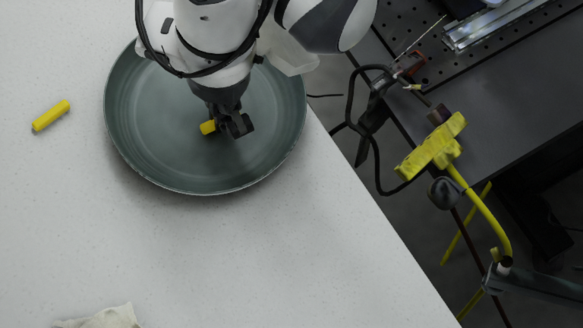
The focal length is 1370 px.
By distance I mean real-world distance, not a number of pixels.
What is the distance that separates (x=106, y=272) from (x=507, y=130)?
0.571 m

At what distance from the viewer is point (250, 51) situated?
4.833 ft

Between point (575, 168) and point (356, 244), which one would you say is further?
point (575, 168)

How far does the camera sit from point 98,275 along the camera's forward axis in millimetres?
1611

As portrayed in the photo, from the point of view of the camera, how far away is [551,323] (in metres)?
2.515

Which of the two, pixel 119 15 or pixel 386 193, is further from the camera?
pixel 386 193

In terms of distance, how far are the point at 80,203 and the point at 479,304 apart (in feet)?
3.560

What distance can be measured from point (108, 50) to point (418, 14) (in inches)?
17.04

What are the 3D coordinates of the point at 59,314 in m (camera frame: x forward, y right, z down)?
(1.589, -0.269, 0.175)

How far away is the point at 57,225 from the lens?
163.4 centimetres

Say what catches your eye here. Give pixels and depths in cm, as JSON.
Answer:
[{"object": "yellow stick", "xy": [51, 114], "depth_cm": 168.1}]

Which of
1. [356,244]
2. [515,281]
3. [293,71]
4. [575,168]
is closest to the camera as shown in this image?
[515,281]

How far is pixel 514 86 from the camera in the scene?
6.052 feet

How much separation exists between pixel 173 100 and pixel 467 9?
430 millimetres

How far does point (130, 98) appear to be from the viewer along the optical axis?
1.701 metres

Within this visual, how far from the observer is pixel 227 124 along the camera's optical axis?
1.584 m

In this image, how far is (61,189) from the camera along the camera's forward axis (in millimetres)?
1654

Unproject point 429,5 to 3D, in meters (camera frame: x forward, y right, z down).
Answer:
(1.876, 0.189, -0.217)
